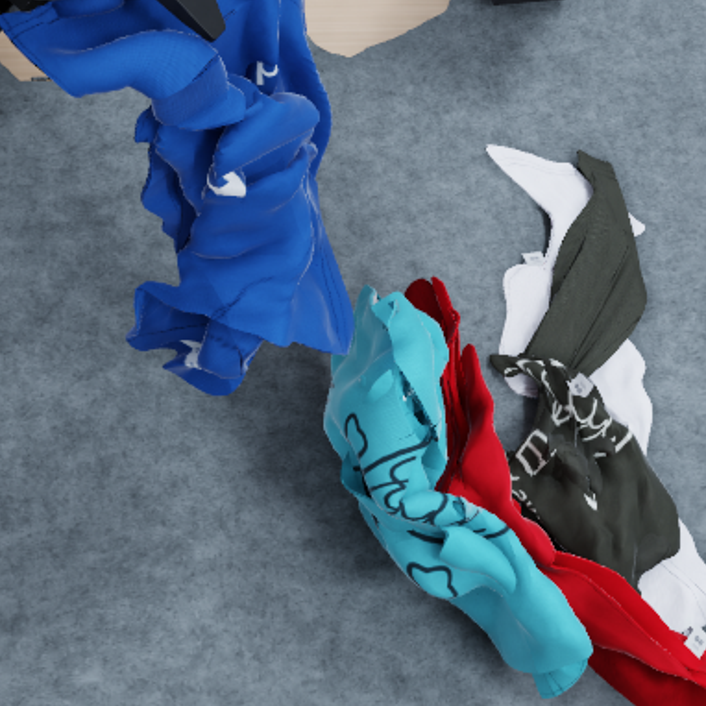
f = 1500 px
The turquoise shirt located at (392, 418) is it farther from camera than the white shirt located at (520, 289)?
no
Checking: how far is the dark olive green shirt located at (596, 309) from pixel (459, 255)?
0.10m
Between the blue shirt located at (272, 108) and the dark olive green shirt located at (596, 309), which is at greater depth?
the dark olive green shirt
